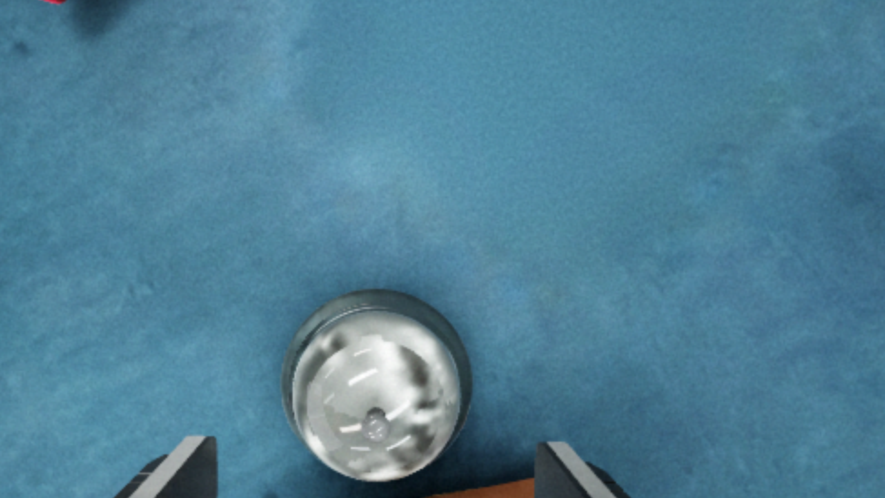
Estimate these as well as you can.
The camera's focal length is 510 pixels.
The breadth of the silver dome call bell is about 8 cm.
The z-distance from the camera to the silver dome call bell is 18 cm.
